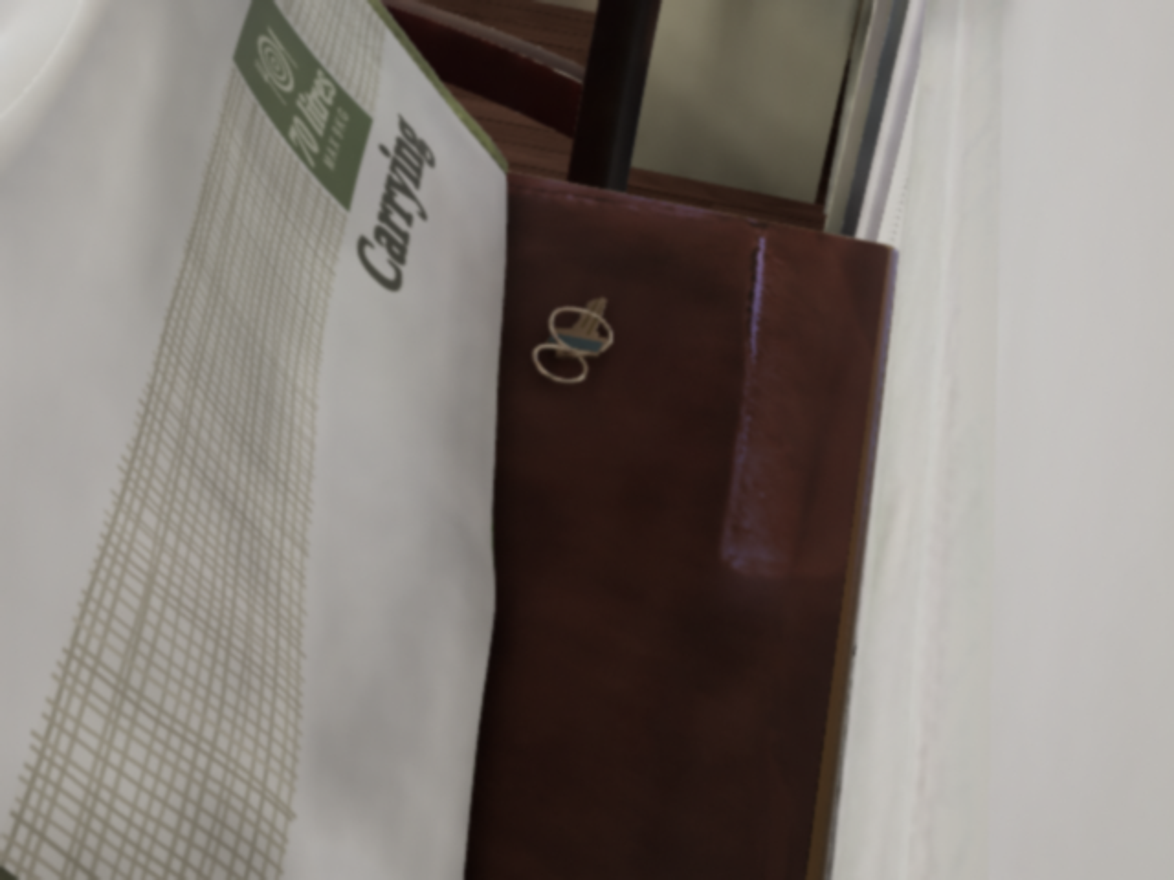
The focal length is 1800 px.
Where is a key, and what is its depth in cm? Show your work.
Location: (593, 345)
Edges: (548, 324), (604, 351)
Size in pixels = √((604 - 548)² + (351 - 324)²) = 62 px
True size ≈ 2.5 cm
Distance = focal length · true size / size in pixels = 1800 · 2.5 / 62 = 72.6 cm
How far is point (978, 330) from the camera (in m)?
0.46
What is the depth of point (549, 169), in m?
2.46
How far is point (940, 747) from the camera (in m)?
0.34
